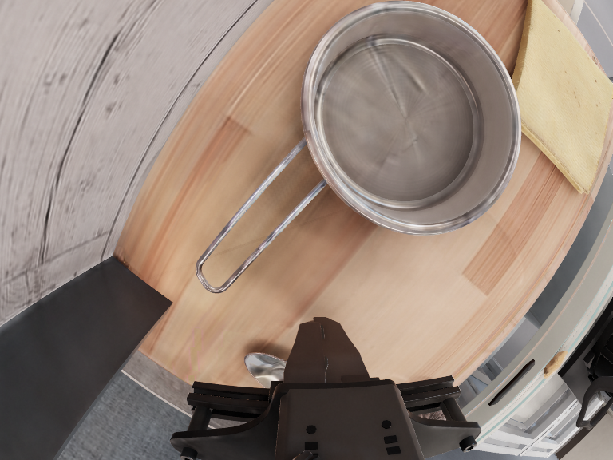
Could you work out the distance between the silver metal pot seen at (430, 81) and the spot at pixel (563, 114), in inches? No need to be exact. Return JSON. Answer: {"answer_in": 4}
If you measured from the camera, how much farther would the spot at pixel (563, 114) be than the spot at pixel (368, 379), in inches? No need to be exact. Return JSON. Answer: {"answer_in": 1}
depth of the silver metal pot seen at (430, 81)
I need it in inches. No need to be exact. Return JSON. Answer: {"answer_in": 4}
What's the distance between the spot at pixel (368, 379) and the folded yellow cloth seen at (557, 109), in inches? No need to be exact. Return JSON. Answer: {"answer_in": 7}
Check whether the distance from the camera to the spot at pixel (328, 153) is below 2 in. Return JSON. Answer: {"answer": false}
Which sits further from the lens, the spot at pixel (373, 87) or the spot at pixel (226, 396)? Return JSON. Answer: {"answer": "spot at pixel (373, 87)"}
